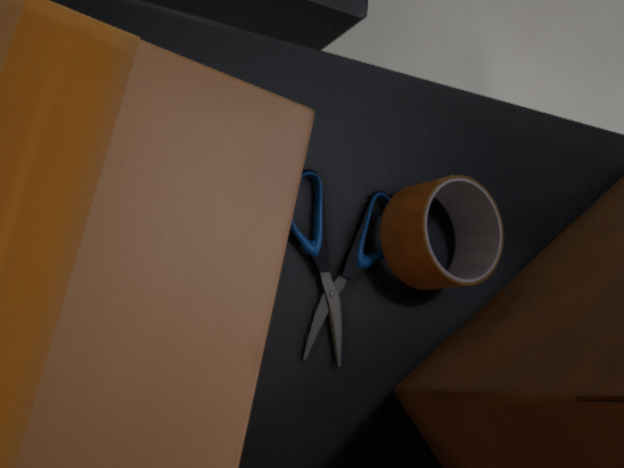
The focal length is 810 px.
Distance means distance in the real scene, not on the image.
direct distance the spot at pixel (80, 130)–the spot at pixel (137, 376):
113 millimetres
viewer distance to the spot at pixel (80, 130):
366 millimetres
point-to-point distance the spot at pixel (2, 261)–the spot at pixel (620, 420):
338 millimetres
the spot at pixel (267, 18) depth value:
1274 millimetres
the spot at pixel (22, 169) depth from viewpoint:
352 millimetres
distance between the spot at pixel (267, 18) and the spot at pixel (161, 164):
943 millimetres
